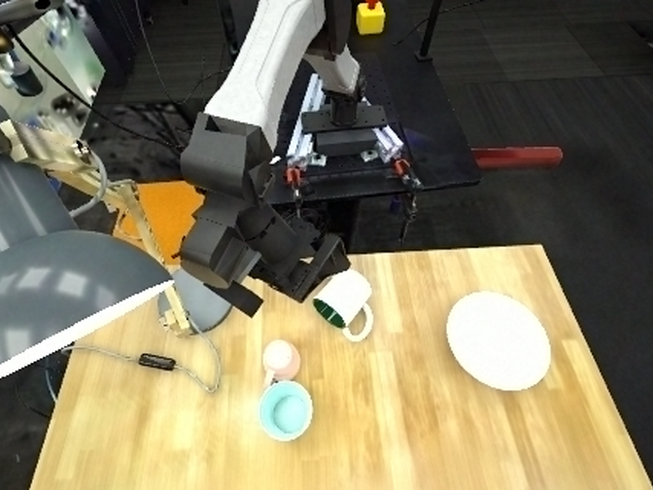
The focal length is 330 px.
### camera to the mint green cup at 288,417 distance pls
(in cm)
52.8cm or so.

### What is the true 3D distance from the desk lamp at 37,307 to the white bowl at 480,343 in cm?
I'd say 61.1cm.

### What distance separates the pink cup at 277,354 from the camera in cm?
Roughly 51.7cm from the viewpoint.

### How far would I have to move to get from the emergency stop button box at 367,19 to the white mug at 341,297 in a straight line in cm?
Straight line: 92.1cm.

### which is nearer, the emergency stop button box at 367,19 or the desk lamp at 37,307
Closer: the desk lamp

